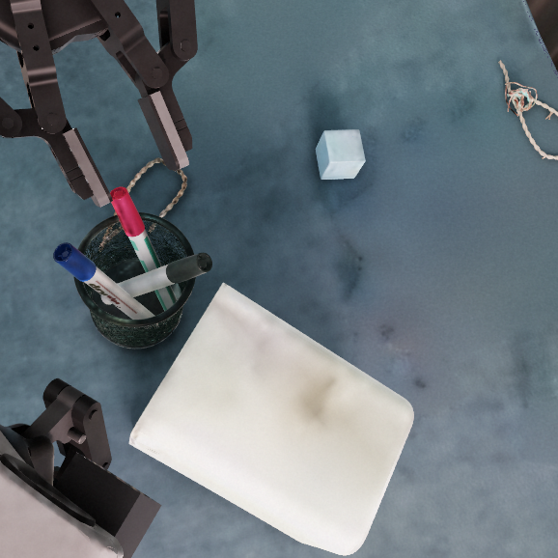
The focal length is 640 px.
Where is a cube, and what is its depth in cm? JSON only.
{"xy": [345, 155], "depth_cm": 59.1}
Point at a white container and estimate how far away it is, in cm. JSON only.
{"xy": [322, 461], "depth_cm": 40.4}
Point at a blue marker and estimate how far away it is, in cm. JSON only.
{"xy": [121, 302], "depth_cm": 49.1}
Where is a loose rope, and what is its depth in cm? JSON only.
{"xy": [519, 104], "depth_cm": 66.5}
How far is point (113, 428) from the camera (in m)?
0.518
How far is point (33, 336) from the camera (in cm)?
53.5
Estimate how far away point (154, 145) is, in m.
0.611
